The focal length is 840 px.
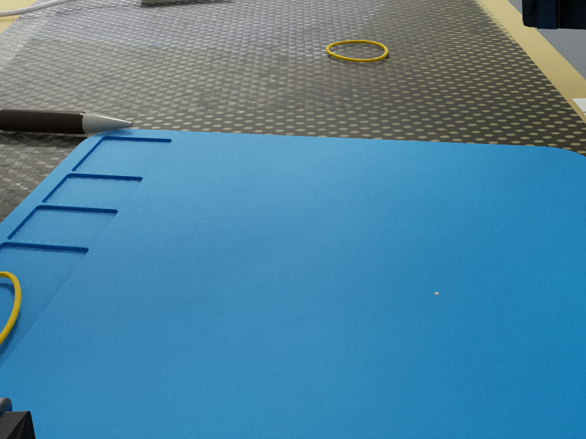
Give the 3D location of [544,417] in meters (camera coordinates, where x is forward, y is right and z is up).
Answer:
(0.199, 0.059, -0.046)

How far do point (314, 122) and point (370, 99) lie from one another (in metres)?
0.040

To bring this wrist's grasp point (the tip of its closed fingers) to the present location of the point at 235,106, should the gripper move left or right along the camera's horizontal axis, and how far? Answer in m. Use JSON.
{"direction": "left", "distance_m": 0.030}

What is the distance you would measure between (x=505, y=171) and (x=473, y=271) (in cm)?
7.6

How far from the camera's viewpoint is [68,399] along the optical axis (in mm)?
207

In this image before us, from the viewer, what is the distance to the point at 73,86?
17.04 inches

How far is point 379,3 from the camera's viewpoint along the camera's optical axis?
57.2 cm

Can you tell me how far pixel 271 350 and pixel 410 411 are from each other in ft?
0.136

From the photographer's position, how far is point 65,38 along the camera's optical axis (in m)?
0.516

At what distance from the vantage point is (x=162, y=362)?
0.219m

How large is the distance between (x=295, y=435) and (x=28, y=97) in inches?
11.21

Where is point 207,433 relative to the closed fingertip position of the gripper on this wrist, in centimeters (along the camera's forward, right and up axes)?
(12.1, -2.2, -2.3)

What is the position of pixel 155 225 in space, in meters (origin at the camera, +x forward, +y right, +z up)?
(0.287, -0.047, -0.002)

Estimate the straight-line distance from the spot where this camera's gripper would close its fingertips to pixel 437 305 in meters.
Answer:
0.171

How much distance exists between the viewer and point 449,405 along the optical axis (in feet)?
0.665

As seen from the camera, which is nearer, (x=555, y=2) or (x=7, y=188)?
(x=555, y=2)

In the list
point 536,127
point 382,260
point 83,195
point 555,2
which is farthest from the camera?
point 536,127

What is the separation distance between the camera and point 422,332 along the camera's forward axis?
22.9 cm

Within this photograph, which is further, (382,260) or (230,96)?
(230,96)

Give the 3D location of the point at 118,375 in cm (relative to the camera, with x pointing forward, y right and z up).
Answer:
(21.4, -4.5, -4.0)

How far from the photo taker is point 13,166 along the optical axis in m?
0.344

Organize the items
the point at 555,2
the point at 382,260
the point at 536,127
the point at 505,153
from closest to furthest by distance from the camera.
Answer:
the point at 382,260 < the point at 555,2 < the point at 505,153 < the point at 536,127

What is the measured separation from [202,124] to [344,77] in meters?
0.092

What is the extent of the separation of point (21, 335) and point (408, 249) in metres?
0.121

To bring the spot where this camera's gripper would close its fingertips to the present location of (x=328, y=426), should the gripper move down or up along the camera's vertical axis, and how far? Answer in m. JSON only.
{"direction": "down", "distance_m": 0.022}

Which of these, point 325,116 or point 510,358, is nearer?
point 510,358

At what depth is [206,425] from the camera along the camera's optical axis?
197mm
